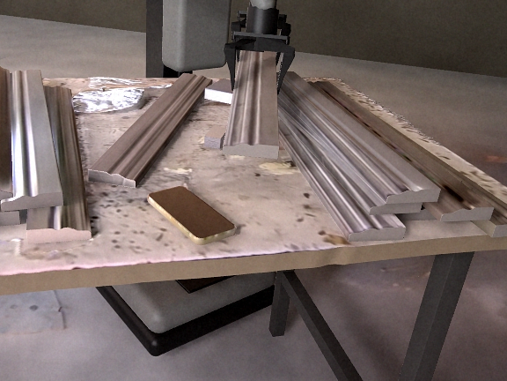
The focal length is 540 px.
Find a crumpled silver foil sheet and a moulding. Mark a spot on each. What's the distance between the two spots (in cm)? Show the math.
Crumpled silver foil sheet: at (104, 99), depth ≈ 112.3 cm
Moulding: at (257, 69), depth ≈ 108.3 cm
Gap across the image ≈ 32.2 cm
Depth gap = 112.3 − 108.3 = 4.0 cm
Straight-line distance = √(gap across the image² + depth gap²) = √(32.2² + 4.0²) = 32.4 cm
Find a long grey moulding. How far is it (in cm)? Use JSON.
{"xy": [32, 133], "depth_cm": 85.2}
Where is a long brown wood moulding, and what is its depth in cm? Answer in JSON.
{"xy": [138, 138], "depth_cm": 92.0}
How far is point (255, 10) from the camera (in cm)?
93.3
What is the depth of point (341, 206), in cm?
76.2
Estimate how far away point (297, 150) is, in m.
0.94
